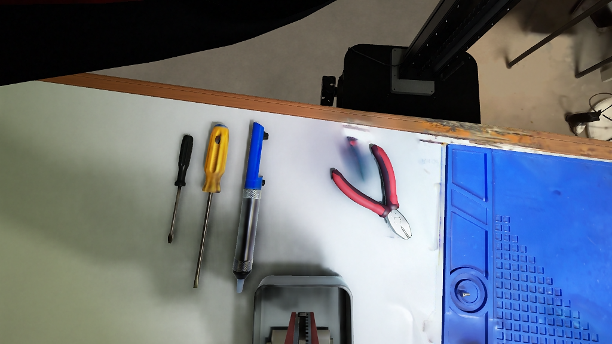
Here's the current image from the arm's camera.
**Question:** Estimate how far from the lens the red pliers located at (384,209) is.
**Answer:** about 21.0 cm

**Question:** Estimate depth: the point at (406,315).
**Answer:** about 20.8 cm

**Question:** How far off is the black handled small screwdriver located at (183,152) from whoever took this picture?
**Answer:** about 22.0 cm

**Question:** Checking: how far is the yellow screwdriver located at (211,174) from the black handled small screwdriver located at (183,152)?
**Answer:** about 4.6 cm

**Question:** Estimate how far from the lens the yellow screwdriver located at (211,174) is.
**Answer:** about 20.9 cm

